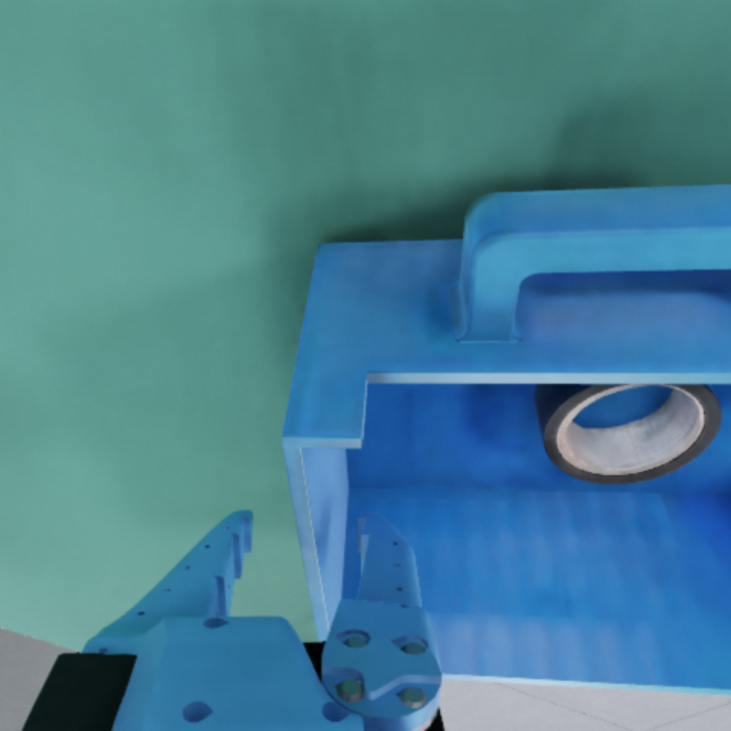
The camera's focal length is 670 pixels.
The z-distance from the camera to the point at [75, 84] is 174 mm.
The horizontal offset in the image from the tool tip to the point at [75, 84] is 59 mm left.
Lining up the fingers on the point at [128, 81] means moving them 44 mm left and 119 mm up.
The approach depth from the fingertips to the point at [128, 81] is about 18 mm.
